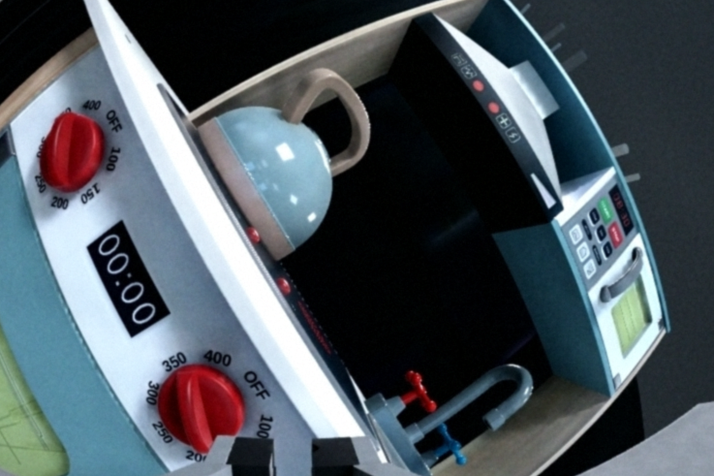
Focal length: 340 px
Question: Should the hand be moved left or right to match up with the microwave door at (616, 306)? Reply in plain English.
Answer: Right, as far as I can tell.

Question: What's the image-vertical offset of the microwave door at (616, 306) from the gripper's line in the wrist camera? Reply in plain English.
Answer: It's 0.006 m up.

Question: Find: distance between gripper tips and the red stove knob at (203, 396). Reply in plain English.
Answer: The gap is 0.060 m.

Question: How much more must the gripper move forward for its fingers to be level with the microwave door at (616, 306)? Reply in plain English.
Answer: It's 0.190 m.

Question: How much should the hand move in the plane at right angles to the fingers to point right at the spot at (632, 291)? Reply in plain English.
Answer: Translate 0.400 m right and 0.021 m up.

Question: If the end effector travels 0.06 m straight along where it's pointed, does it stop short of the blue green teapot at (294, 201)?
Answer: Yes

